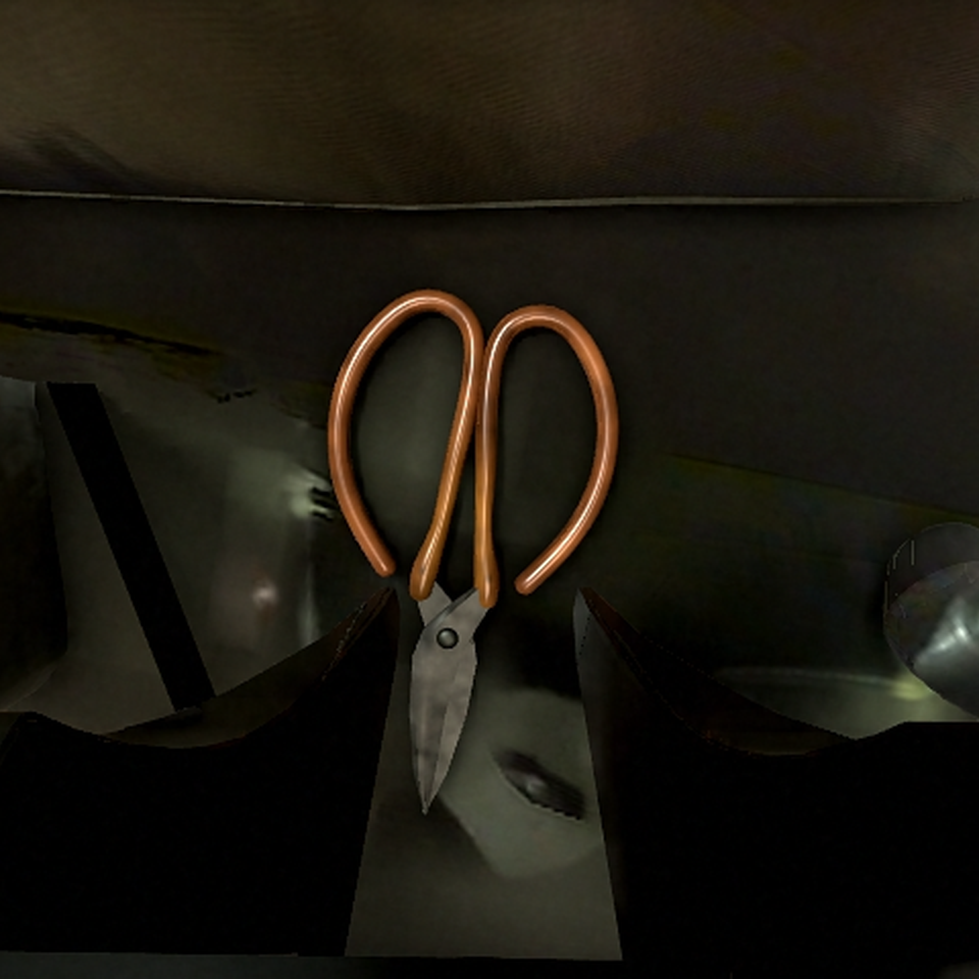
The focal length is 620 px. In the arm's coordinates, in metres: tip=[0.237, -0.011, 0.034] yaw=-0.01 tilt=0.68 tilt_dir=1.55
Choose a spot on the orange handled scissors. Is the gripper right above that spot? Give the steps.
Orange handled scissors: pixel (443, 684)
Spot straight below the gripper: (488, 517)
Error right in the image: about -0.017 m
Error up in the image: about -0.064 m
Image right, in the arm's axes = (cos(yaw), sin(yaw)) = (cos(-0.01), sin(-0.01)) = (1.000, -0.010)
Image up, in the arm's axes = (-sin(yaw), cos(yaw)) = (0.010, 1.000)
Move = error right * image right + error up * image up = -0.017 * (1.000, -0.010) + (-0.064) * (0.010, 1.000) = (-0.018, -0.064) m
New position = tip + move = (0.237, -0.011) + (-0.018, -0.064) = (0.219, -0.075) m
Distance to move = sqrt((-0.018)^2 + (-0.064)^2) = 0.066 m
Lined up (within 0.02 m)? 0.066 >= 0.02, so no
